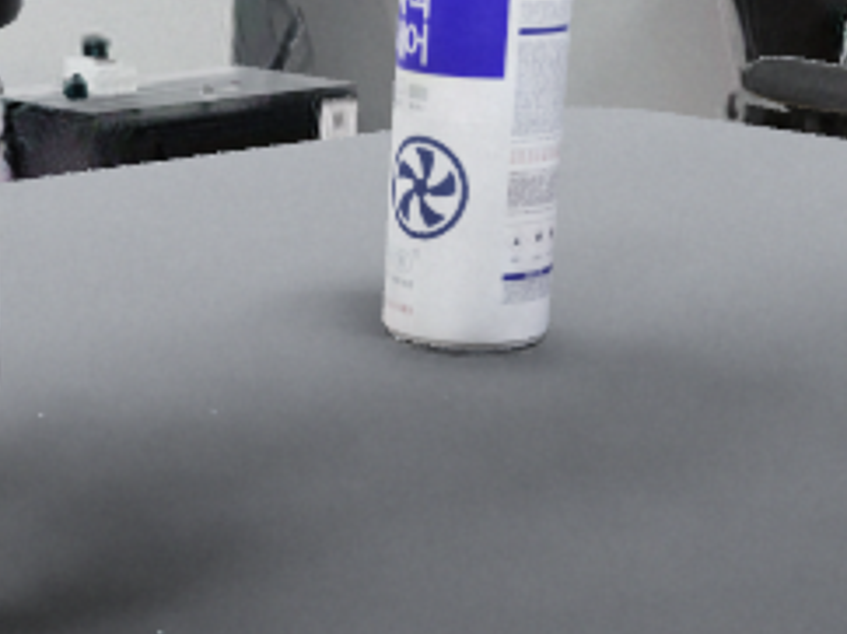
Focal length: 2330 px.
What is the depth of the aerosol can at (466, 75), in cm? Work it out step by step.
Real size: about 5.9 cm
Edge pixels: (396, 70), (566, 83)
Apparent size = sqrt((566 - 396)^2 + (83 - 70)^2) = 170 px
Depth = focal length * real size / apparent size = 2330 * 5.9 / 170 = 80.9 cm
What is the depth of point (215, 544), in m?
0.631
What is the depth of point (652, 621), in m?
0.583
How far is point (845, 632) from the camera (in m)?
0.579
